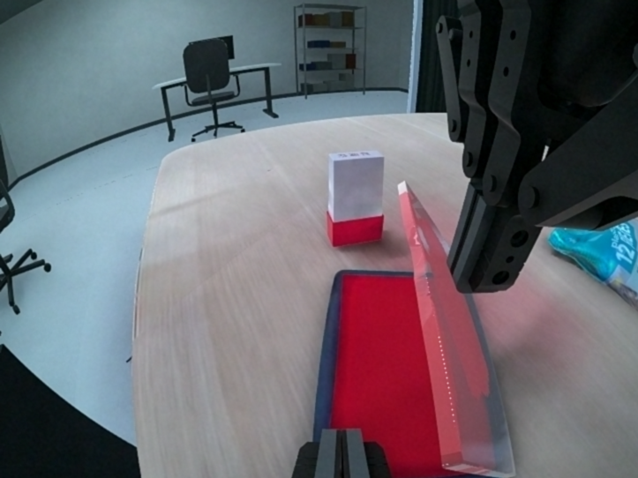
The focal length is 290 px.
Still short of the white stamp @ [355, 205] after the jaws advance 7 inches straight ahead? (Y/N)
N
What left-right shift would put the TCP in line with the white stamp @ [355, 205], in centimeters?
1 to the right
